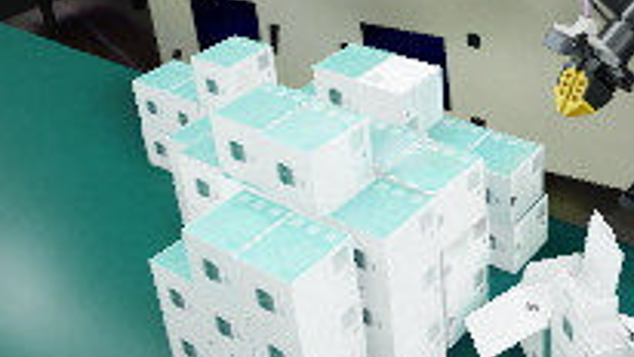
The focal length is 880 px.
What distance separates the spot at (149,140) from the camera (centimetres)? Answer: 166
Need to know if the spot at (84,207) is further from the camera than the spot at (247,158). Answer: Yes
For this image, determine the depth of the spot at (607,272). Measure in centimetres. Answer: 106
What's the distance to the spot at (93,260) from the camera position (centimetres)? Answer: 146
At what distance from the camera does the spot at (306,204) appear (centimetres)? Answer: 103
Depth to the spot at (81,263), please. Measure in centimetres. Answer: 145
